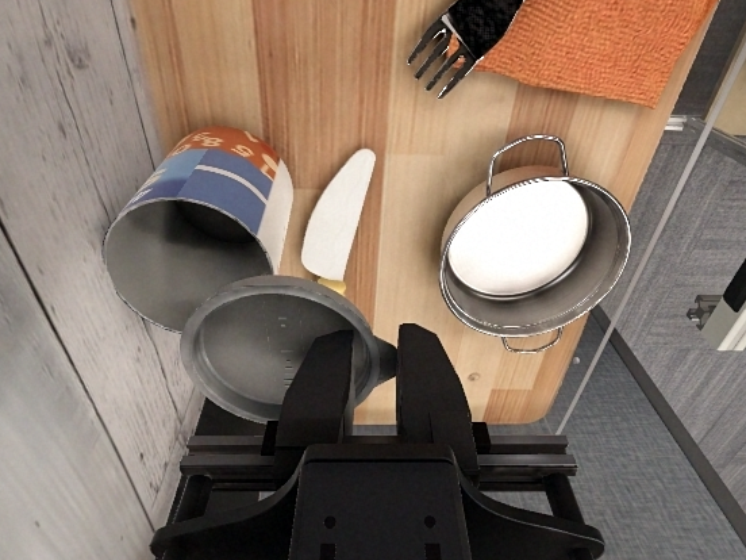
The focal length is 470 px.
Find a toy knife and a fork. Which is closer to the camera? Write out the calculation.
Toy knife: at (318, 254), depth ≈ 25.7 cm
Fork: at (489, 4), depth ≈ 18.8 cm
Depths: 18.8 < 25.7
Closer to the camera: fork
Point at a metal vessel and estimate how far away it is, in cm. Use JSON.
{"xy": [523, 275], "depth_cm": 27.9}
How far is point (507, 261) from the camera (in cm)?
27.3
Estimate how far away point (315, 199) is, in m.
0.246
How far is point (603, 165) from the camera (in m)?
0.241
